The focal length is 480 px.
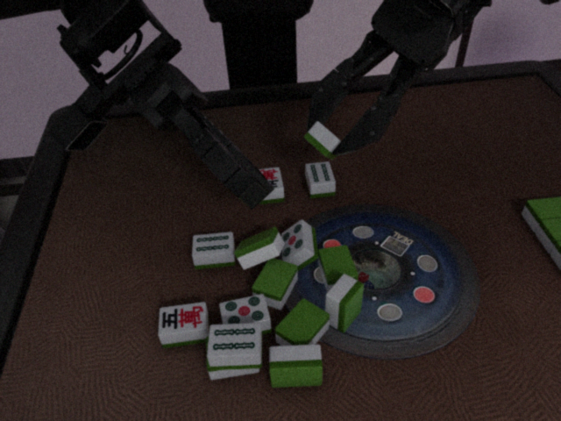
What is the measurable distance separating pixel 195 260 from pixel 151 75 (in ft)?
0.704

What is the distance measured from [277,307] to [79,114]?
301 mm

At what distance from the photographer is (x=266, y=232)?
1.862ft

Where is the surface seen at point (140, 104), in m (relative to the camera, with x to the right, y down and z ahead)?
(-0.147, -0.111, 0.509)

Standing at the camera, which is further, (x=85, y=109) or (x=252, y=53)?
(x=252, y=53)

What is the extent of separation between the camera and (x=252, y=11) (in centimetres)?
76.6

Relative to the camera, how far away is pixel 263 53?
3.277ft

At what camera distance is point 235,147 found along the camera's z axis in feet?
1.886

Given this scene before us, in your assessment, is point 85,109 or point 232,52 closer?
point 85,109

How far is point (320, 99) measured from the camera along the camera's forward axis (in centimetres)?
56.2

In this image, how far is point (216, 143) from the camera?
0.498 meters

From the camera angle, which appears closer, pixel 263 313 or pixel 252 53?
pixel 263 313

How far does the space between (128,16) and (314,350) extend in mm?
397

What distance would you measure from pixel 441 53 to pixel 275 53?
532 mm

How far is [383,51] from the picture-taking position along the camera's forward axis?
530 millimetres

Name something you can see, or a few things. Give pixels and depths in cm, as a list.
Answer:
- mahjong tile (261, 251): 55.3 cm

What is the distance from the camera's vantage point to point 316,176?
2.203 ft

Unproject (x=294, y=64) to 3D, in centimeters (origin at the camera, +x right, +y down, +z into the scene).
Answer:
(2.9, -31.0, 102.6)
